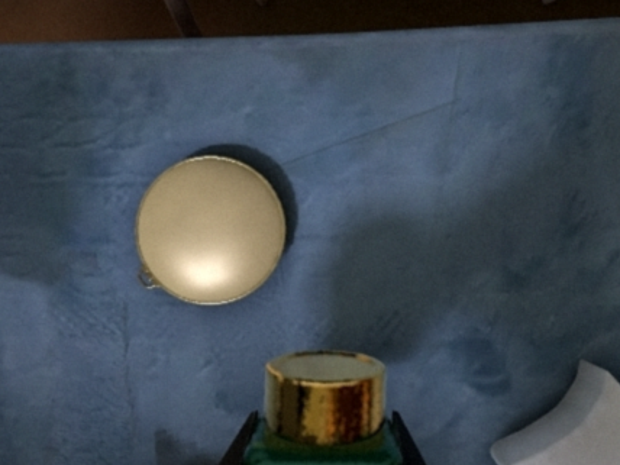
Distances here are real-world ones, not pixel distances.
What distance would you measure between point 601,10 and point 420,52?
3.069 ft

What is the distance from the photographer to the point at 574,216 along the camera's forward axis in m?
0.17

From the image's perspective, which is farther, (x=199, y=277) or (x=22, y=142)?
(x=22, y=142)

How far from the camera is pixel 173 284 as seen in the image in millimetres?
168

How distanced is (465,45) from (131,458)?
0.22 metres

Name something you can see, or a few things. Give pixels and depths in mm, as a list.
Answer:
- round case [213,232]: 163 mm

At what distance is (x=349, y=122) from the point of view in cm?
17.9

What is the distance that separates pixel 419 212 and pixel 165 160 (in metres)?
0.11

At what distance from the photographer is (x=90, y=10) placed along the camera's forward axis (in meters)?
0.92

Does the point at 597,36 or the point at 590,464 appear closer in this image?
the point at 590,464

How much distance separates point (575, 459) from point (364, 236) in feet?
0.37

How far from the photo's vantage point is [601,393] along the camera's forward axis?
15.3cm

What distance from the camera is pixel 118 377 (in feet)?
0.60

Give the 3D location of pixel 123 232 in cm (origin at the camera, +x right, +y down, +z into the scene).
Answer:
(-7.5, 0.0, 18.4)

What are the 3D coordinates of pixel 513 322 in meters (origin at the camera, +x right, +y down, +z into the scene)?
(0.083, 0.036, 0.173)

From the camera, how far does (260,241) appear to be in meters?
0.16

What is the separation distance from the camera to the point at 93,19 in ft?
3.02
